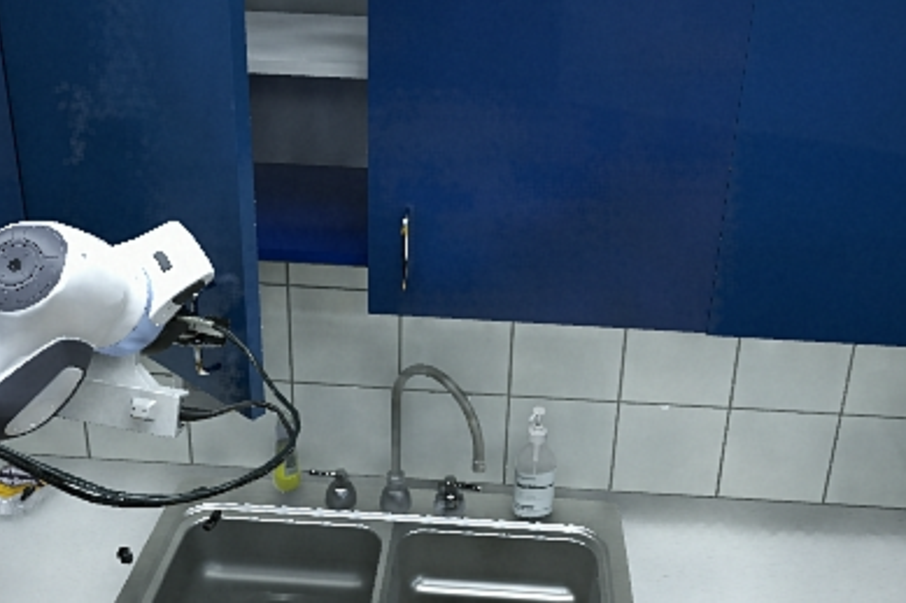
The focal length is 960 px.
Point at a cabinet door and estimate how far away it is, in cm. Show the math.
Location: (492, 50)
Endpoints: (368, 48), (747, 48)
Size in pixels = 747 - 368 = 379 px
True size ≈ 45.5 cm
Depth = focal length × true size / size in pixels = 960 × 45.5 / 379 = 115.3 cm
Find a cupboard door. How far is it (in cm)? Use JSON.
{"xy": [876, 112], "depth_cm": 115.8}
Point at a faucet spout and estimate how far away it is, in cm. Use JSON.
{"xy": [427, 371], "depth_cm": 159.7}
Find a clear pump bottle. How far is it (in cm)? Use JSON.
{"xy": [525, 490], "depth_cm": 172.2}
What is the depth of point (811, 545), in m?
1.714
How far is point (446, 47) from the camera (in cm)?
115.8
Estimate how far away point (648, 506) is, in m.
1.797
